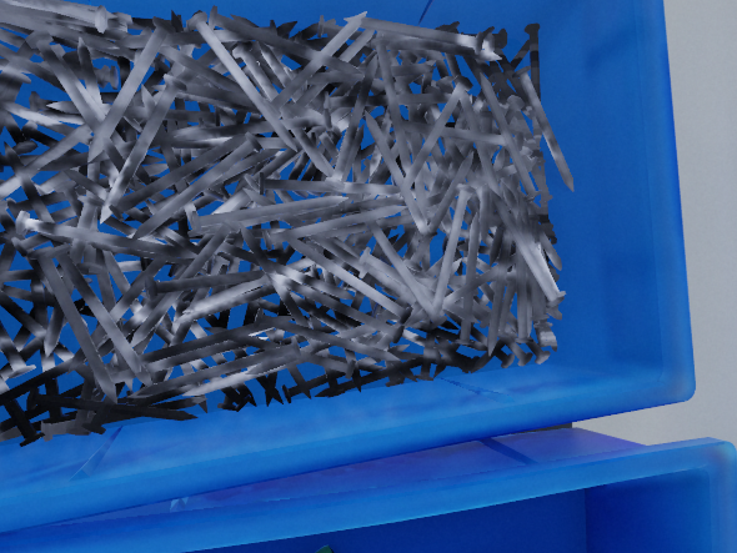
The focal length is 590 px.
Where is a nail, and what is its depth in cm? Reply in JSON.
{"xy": [174, 209], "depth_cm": 11.0}
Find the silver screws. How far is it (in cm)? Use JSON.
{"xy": [31, 323], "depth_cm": 11.2}
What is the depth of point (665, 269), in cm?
11.3
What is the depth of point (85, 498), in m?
0.081
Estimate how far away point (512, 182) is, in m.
0.140
